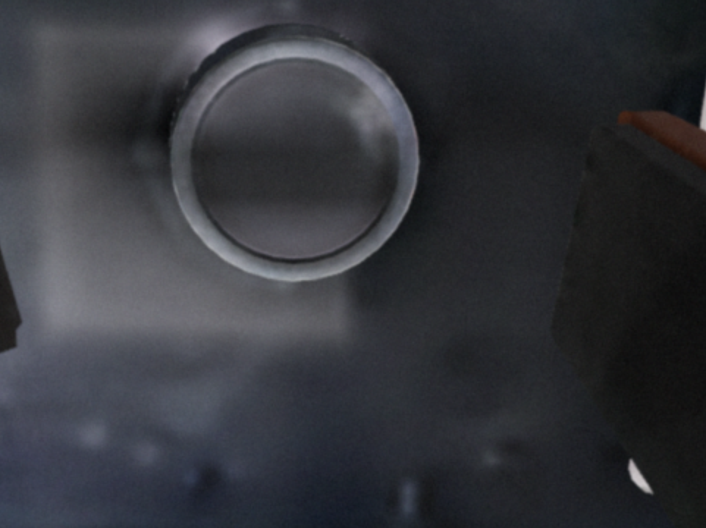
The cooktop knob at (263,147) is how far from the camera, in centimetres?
10.1
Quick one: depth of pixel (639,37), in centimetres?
13.0
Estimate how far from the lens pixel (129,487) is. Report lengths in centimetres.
14.5
